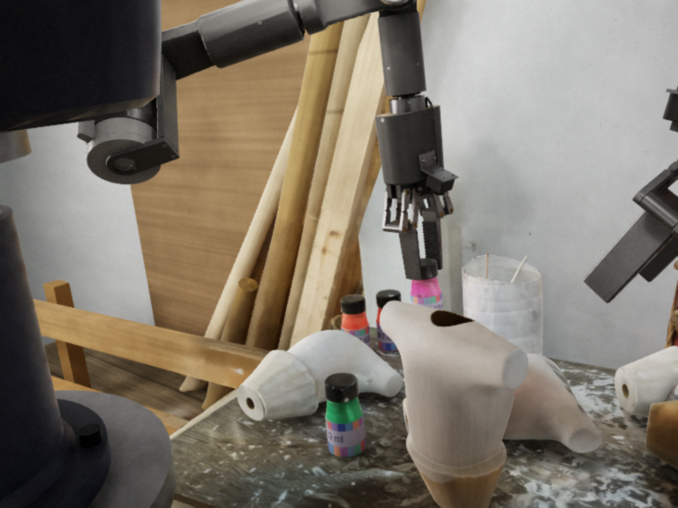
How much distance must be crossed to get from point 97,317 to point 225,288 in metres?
0.30

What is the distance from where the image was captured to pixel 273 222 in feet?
5.00

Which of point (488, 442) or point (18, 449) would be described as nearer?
point (18, 449)

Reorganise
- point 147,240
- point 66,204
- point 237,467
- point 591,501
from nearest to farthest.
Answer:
point 591,501 < point 237,467 < point 147,240 < point 66,204

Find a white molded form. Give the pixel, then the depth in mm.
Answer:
[454,388], 528 mm

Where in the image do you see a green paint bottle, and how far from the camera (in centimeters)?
(351,430), 68.2 centimeters

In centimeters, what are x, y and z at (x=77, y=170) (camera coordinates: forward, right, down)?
(210.0, -84.0, -26.8)

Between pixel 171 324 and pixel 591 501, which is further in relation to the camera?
pixel 171 324

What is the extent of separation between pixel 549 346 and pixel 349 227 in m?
0.43

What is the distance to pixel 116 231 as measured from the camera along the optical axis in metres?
2.04

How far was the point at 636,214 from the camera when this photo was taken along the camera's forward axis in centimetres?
106.6

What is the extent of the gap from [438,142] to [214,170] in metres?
0.94

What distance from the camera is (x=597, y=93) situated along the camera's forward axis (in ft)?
3.42

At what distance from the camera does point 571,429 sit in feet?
2.08

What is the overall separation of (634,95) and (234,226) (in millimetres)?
955

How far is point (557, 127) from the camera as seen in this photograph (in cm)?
108.3

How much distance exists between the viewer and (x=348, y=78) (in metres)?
1.03

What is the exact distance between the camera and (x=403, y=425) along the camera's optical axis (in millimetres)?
743

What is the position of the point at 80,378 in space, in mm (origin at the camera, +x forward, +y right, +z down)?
(1820, -718, 347)
